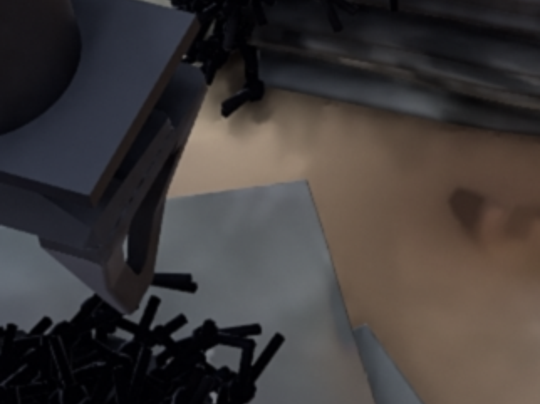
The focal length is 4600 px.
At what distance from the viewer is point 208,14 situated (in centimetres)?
162.5

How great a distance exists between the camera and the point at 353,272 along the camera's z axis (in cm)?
163.7

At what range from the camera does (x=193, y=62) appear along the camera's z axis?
1.67 m

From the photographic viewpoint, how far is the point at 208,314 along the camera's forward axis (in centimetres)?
156.3

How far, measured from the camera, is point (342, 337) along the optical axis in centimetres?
156.7

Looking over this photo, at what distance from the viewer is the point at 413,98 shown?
1.67 metres
